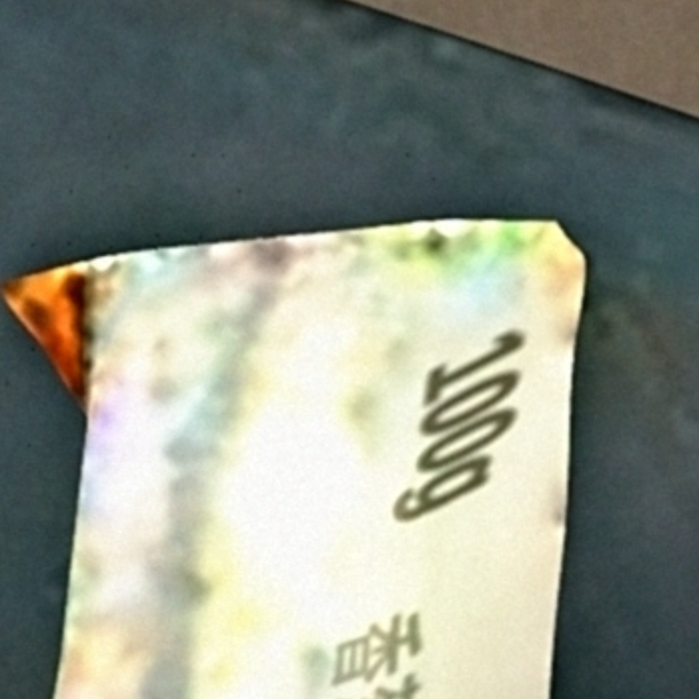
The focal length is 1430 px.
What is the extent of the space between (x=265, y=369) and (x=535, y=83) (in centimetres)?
7.5

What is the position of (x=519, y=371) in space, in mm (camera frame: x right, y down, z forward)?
(28, 4, 237)

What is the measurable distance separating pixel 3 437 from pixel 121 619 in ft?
0.169

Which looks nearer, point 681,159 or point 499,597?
point 499,597

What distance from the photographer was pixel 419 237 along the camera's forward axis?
0.808 ft

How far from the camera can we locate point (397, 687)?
22.3 centimetres

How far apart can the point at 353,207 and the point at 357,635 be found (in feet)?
0.267

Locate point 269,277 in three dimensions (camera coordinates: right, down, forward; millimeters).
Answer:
(-14, -12, 247)

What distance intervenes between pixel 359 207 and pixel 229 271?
0.030 meters

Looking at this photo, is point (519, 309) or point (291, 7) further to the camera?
point (291, 7)

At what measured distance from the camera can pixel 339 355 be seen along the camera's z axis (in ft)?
0.778

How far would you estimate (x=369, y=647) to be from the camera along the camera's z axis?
0.224 metres

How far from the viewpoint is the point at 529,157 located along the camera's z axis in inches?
10.40

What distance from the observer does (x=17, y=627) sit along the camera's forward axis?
0.263 metres

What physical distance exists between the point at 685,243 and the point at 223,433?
94 mm

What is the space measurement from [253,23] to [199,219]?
1.45 inches

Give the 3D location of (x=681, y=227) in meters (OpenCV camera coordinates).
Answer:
(0.061, -0.022, 0.265)

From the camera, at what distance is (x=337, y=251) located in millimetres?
248

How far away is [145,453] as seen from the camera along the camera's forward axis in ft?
0.773

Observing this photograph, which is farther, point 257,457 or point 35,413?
point 35,413

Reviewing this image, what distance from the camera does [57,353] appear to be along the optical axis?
252mm
